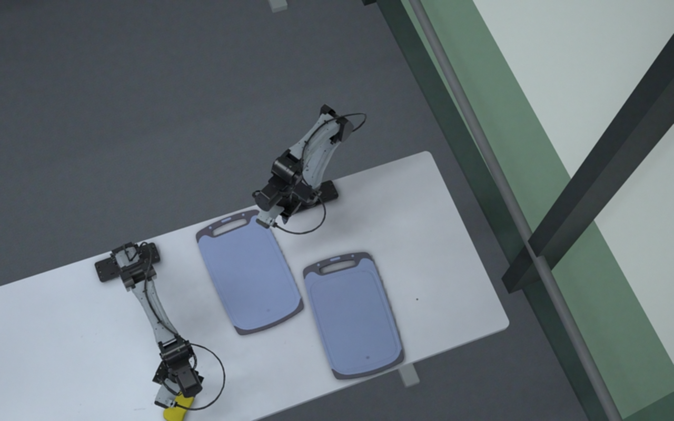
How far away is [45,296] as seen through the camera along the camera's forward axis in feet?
9.794

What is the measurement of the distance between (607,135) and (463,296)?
0.706 meters

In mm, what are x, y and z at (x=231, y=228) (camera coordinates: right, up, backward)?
(-346, -59, -3118)

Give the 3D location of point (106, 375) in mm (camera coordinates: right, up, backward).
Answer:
(-701, -502, -2897)

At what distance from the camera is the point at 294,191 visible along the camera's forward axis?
3046 mm

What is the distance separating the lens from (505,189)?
3.605 m

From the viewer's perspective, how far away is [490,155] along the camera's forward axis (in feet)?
12.001

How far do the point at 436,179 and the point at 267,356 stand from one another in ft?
2.745

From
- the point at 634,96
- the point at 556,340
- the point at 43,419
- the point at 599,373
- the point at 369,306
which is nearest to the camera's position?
the point at 634,96

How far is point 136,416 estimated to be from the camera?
2853mm

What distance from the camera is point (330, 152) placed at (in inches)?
115.70

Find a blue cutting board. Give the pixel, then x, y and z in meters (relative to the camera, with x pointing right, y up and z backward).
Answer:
(335, 300), at (-0.004, -0.287, -3.023)

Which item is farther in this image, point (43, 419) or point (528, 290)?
point (528, 290)

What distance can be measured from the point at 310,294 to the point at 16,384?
0.934m

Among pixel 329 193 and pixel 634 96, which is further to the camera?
pixel 329 193

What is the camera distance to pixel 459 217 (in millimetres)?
3187

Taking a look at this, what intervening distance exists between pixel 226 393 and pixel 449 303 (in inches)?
29.96

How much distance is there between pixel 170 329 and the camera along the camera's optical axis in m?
2.584
